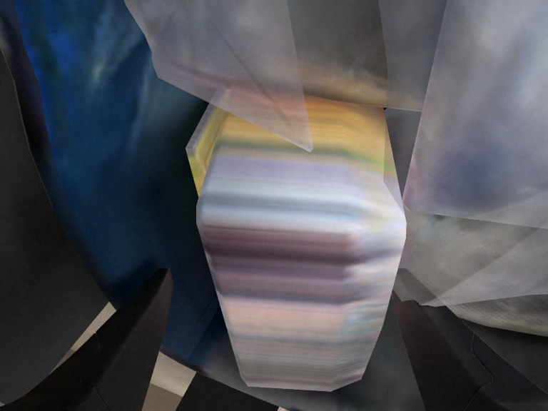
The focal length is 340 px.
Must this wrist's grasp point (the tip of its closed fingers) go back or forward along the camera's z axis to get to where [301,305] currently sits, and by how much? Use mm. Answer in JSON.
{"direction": "back", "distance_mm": 29}

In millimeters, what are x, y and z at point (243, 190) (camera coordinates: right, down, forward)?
(-8, -4, 90)

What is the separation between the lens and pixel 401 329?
0.126 metres

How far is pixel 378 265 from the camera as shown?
96 millimetres

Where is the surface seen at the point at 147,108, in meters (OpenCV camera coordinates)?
(-0.042, -0.032, 0.115)

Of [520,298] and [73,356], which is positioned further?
[520,298]

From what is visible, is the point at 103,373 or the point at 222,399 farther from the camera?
the point at 222,399

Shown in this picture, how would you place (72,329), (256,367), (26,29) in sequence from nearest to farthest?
1. (26,29)
2. (256,367)
3. (72,329)

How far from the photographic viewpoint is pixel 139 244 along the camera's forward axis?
0.437 feet

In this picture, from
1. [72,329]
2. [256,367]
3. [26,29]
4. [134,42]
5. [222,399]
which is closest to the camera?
[26,29]

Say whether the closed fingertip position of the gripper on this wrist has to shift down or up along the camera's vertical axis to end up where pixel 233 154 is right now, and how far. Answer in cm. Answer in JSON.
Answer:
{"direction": "up", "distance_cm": 4.3}

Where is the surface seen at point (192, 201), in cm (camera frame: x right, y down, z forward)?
(-3.7, -0.2, 15.7)

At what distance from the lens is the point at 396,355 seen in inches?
6.36

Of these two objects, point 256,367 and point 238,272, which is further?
point 256,367

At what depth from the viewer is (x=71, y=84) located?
8.8 centimetres

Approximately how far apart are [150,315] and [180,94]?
0.258ft

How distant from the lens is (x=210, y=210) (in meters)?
0.086

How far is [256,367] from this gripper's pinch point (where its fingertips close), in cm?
3.8

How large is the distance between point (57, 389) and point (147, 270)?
6.1 cm

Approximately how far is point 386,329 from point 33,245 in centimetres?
18.2

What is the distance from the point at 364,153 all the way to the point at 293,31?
0.042m

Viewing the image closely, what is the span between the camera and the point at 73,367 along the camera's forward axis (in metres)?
0.091

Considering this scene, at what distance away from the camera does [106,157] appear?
4.17 inches

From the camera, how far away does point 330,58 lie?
0.341 ft

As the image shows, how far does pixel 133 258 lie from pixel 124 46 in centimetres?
7.6

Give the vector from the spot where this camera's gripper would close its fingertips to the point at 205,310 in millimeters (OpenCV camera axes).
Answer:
(-38, 26, 41)

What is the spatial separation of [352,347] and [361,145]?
7.3 centimetres
